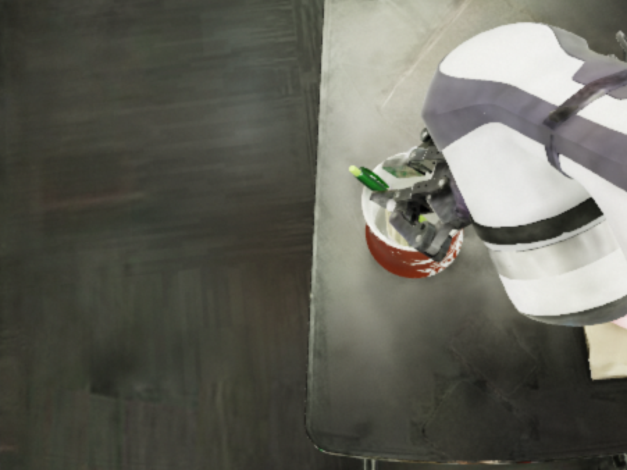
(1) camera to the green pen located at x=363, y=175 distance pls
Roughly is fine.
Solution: 0.9m
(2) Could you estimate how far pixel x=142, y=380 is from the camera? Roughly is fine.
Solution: 2.0m
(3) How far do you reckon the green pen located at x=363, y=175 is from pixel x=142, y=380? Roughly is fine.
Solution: 1.2m
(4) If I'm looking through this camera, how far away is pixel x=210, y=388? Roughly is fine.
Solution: 2.0m
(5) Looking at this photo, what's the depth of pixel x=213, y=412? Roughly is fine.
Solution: 1.9m
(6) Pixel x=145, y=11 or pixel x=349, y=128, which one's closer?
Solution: Pixel x=349, y=128
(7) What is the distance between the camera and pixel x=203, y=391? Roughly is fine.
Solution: 2.0m
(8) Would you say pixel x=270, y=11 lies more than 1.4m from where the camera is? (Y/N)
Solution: Y
